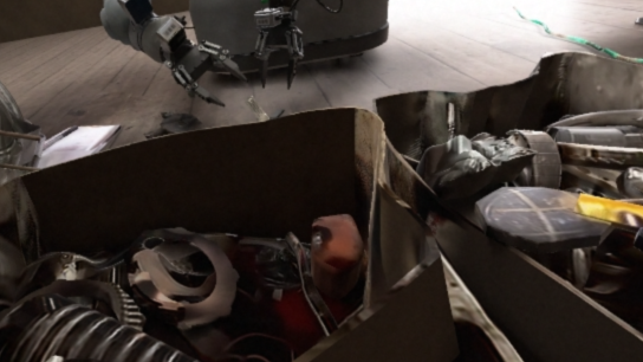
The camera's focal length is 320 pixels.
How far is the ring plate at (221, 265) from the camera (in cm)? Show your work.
Physical size ≈ 9.4 cm
Opposite edges: (132, 290), (230, 262)
Apparent size = √((230 - 132)² + (290 - 262)²) = 102 px
Distance = focal length · physical size / apparent size = 320 · 9.4 / 102 = 29.5 cm
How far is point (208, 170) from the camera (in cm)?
33.0
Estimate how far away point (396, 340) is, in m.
0.13
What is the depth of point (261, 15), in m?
0.62
